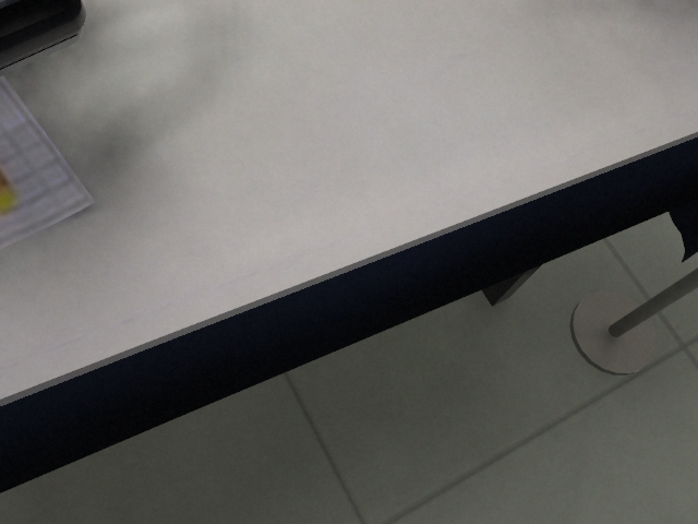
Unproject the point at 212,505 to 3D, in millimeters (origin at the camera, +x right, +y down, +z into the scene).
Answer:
(-184, 328, 920)

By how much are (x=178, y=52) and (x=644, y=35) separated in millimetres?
235

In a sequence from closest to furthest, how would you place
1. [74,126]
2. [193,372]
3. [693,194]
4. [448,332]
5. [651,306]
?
[74,126], [193,372], [693,194], [651,306], [448,332]

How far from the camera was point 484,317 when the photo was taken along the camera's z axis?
1.097 m

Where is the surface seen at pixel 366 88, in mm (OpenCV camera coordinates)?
(8, -79, 315)

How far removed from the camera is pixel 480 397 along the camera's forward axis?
40.95 inches

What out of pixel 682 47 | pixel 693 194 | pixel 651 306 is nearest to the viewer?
pixel 682 47

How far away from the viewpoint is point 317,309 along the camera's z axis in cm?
30.7

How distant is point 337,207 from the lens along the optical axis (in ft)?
0.941

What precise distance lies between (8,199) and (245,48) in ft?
0.404

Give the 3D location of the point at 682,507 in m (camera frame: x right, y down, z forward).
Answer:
(0.490, 0.360, 1.018)

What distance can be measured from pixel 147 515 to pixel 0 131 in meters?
0.747

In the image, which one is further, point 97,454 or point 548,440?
point 548,440

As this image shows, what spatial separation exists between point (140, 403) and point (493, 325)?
0.847 m

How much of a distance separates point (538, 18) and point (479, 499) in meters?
0.783

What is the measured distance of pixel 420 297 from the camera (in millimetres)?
374

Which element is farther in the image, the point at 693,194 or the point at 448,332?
the point at 448,332

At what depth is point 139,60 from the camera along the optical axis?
30.3 centimetres

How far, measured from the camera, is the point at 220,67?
0.308 meters

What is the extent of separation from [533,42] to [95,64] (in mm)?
209

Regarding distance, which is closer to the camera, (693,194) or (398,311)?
(398,311)

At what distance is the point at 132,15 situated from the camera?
1.024 feet

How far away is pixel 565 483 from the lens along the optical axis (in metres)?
1.006
